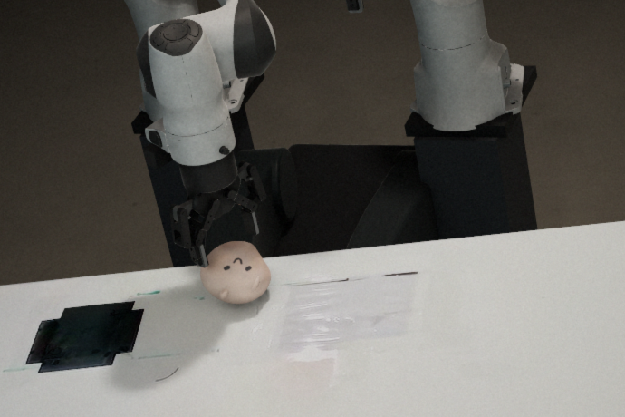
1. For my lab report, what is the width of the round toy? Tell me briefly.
The width of the round toy is 0.3 feet.
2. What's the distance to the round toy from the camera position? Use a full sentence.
The image puts the round toy at a depth of 8.8 feet.
